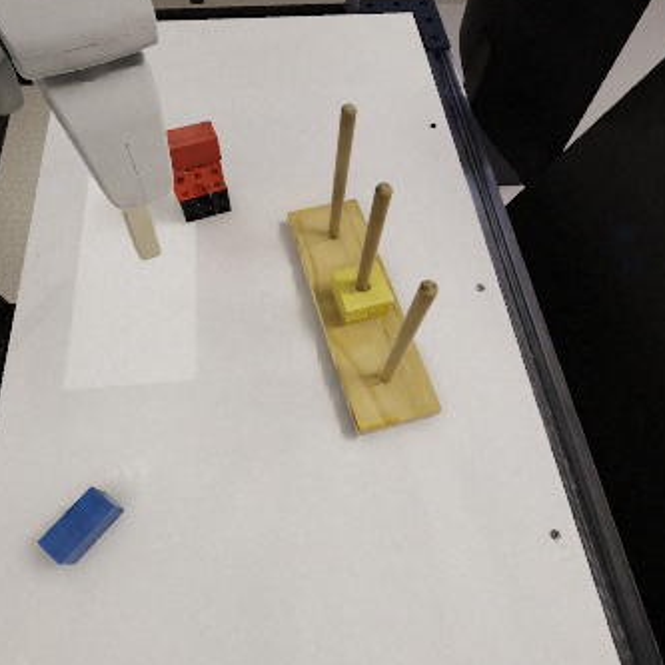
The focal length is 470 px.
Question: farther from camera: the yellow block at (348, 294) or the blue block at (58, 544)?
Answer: the yellow block

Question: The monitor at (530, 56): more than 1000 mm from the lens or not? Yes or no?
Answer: no

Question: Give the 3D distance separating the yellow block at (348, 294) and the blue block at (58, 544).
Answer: around 341 mm

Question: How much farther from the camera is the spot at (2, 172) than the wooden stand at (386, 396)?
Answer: around 1396 mm

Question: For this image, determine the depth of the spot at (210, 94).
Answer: around 676 mm

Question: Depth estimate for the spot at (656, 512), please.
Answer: around 522 mm

